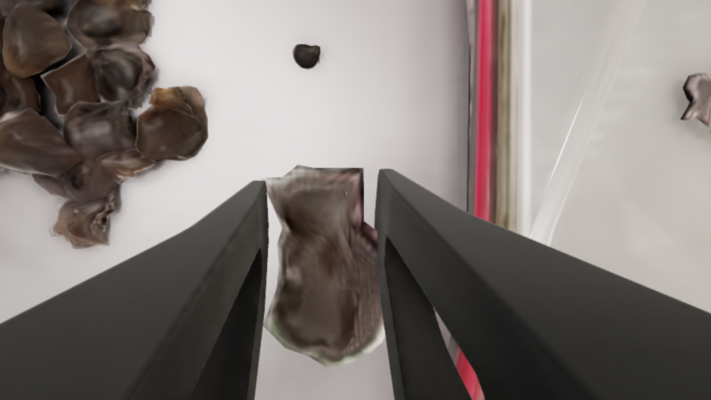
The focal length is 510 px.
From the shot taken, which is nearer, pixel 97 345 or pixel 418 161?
pixel 97 345

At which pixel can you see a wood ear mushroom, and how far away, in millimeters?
(337, 274), 100 millimeters

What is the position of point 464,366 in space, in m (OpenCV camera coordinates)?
(0.042, 0.065, 0.209)

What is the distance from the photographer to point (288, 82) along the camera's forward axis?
0.265 m

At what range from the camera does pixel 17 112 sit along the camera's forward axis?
23.1cm

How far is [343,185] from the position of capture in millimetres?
99

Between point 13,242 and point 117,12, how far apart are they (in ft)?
0.428

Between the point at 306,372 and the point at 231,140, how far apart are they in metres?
0.128

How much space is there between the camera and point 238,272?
71 mm

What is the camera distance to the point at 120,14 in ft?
0.792

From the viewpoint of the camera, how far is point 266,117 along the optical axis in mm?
265

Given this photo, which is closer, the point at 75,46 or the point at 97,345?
the point at 97,345

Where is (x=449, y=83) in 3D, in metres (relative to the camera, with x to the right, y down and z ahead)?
(0.049, -0.062, 0.275)

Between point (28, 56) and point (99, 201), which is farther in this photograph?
point (99, 201)

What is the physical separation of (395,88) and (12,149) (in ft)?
0.611

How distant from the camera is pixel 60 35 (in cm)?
23.3

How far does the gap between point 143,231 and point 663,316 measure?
0.256 meters

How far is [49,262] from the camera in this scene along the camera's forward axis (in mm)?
255
